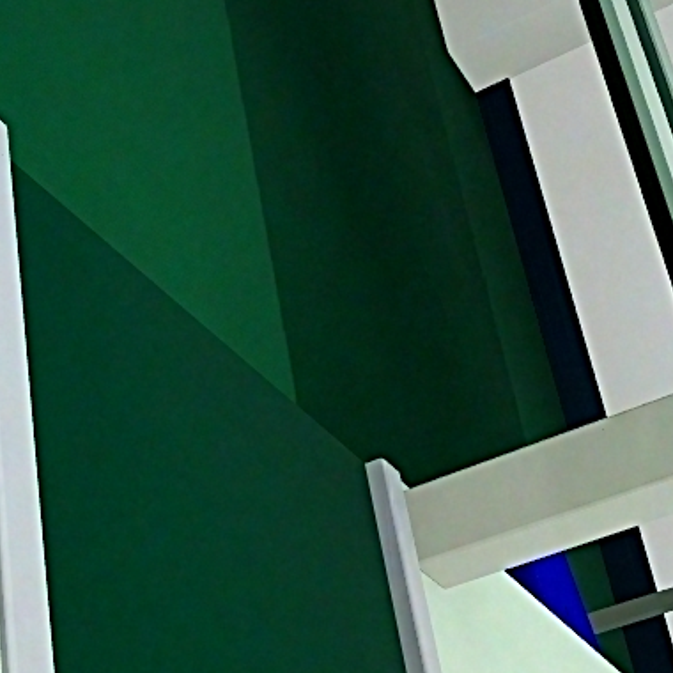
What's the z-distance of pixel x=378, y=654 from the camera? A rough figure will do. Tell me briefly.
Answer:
68 cm from the camera.
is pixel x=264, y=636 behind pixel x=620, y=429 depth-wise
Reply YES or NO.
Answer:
NO
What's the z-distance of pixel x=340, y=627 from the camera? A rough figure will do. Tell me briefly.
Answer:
It's 65 cm away.
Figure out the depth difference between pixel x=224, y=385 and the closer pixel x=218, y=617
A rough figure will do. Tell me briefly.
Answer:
Approximately 9 cm.
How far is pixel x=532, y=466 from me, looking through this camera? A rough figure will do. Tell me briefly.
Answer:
The camera is 74 cm from pixel x=532, y=466.
